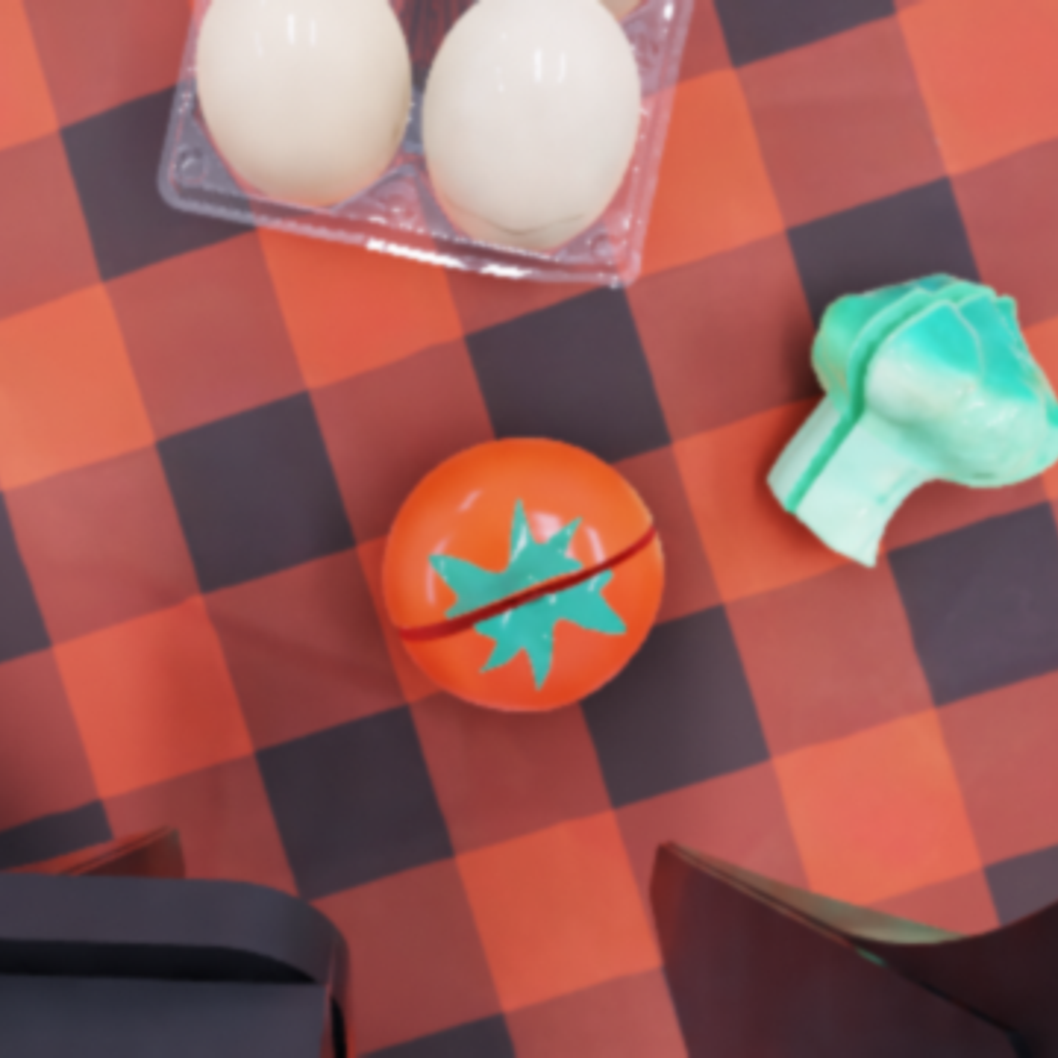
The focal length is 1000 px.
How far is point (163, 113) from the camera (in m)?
0.248
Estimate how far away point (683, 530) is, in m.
0.245
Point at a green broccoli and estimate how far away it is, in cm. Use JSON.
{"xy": [1003, 421], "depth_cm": 18.9}
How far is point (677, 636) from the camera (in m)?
0.245
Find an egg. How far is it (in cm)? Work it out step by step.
Pixel: (542, 163)
Endpoints: (423, 116), (639, 116)
Size in pixels = 639 − 423 = 216 px
True size ≈ 4.1 cm
Depth = focal length × true size / size in pixels = 1000 × 4.1 / 216 = 19.0 cm
